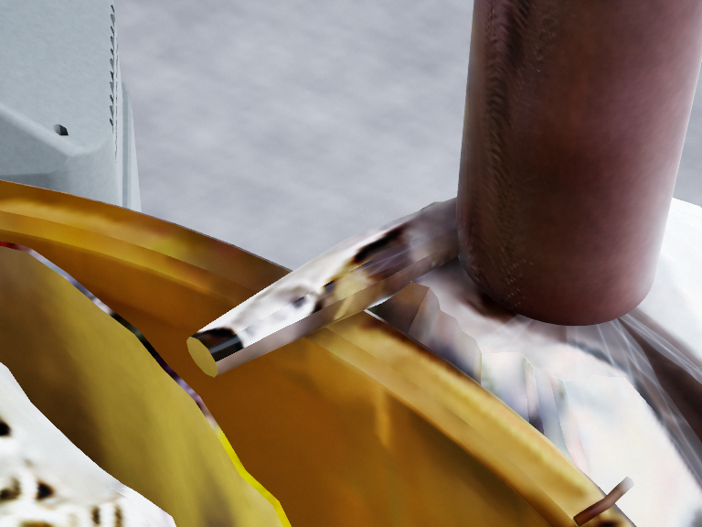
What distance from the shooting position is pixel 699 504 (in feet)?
1.409

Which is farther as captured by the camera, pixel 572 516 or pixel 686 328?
pixel 686 328

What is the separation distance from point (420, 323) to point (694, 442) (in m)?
0.067

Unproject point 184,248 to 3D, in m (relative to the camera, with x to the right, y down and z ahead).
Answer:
(-0.038, -0.003, 0.438)

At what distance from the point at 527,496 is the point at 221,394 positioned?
0.093m

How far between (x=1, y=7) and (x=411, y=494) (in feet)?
3.093

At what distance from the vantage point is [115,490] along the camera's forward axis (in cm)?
39.0

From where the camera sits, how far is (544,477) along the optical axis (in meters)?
0.401

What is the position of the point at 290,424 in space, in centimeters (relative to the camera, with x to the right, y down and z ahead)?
(-1.5, 3.9, 45.4)

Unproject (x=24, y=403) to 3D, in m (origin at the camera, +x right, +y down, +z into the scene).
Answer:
(-0.070, 0.030, 0.405)

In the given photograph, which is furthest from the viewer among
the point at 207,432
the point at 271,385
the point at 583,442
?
the point at 271,385

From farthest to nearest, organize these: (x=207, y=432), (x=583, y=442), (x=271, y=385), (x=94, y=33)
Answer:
(x=94, y=33), (x=271, y=385), (x=583, y=442), (x=207, y=432)

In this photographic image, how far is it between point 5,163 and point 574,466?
918 mm

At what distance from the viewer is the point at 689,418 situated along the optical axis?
1.401 ft

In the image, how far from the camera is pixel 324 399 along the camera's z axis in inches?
17.24

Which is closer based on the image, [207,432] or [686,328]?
[207,432]

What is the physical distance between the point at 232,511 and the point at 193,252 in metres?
0.071

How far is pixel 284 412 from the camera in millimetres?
451

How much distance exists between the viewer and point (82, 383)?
44.0cm

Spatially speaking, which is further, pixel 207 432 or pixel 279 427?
pixel 279 427

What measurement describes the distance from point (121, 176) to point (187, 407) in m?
1.023

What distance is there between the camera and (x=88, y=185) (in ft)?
4.271

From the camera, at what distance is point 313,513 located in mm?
474
